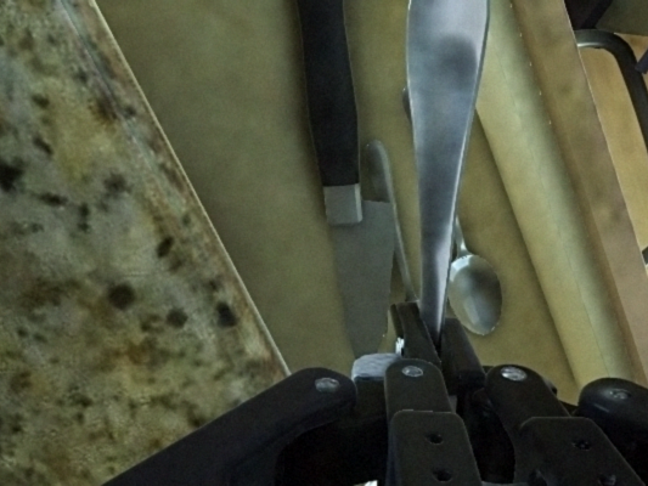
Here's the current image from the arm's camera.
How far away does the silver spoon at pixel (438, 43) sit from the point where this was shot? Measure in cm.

15.4 cm

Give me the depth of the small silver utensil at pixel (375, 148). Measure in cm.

35.7 cm

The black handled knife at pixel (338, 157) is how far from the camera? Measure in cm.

34.2 cm

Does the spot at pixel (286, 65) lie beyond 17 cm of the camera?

Yes

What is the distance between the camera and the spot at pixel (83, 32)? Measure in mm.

199 mm

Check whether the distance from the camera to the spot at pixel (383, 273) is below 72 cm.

Yes

